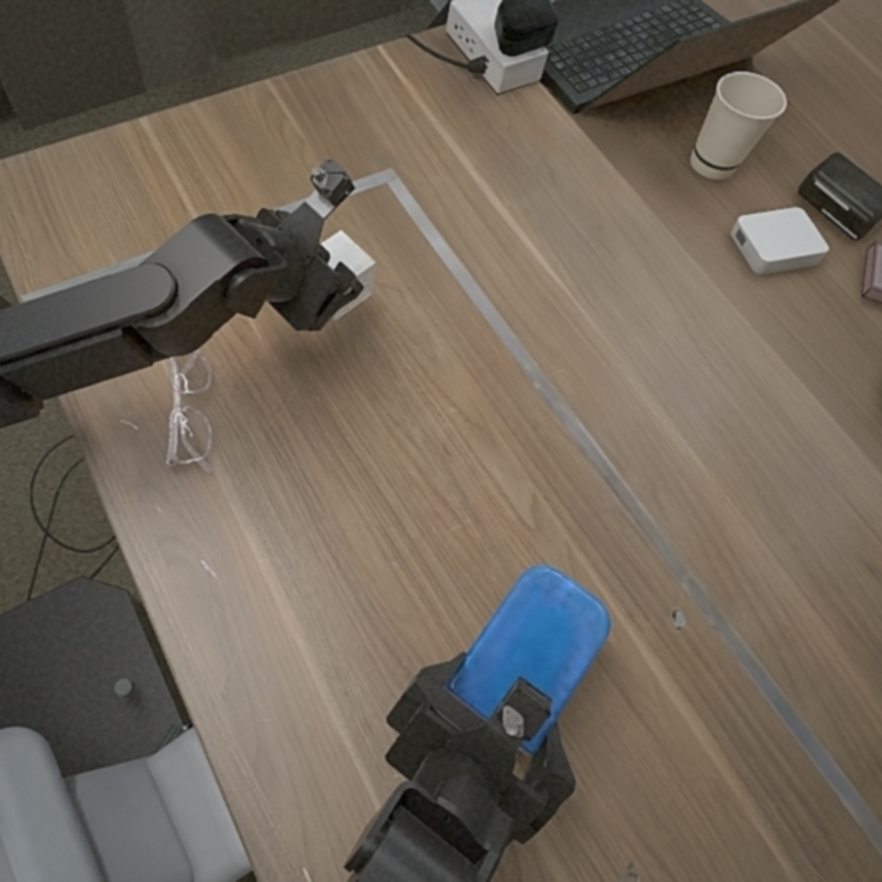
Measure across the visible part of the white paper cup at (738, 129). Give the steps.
True size ~ 7.5 cm
Edge pixels: (709, 106), (755, 143)
Size in the image = sqrt((755 - 709)**2 + (143 - 106)**2) = 59 px
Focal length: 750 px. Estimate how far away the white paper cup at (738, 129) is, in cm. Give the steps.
Distance from the camera = focal length * true size / size in the image = 750 * 7.5 / 59 = 95.3 cm
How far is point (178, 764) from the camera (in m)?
1.024
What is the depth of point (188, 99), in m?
2.192
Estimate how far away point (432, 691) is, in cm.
53.1
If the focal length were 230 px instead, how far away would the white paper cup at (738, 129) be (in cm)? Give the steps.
Distance from the camera = focal length * true size / size in the image = 230 * 7.5 / 59 = 29.2 cm
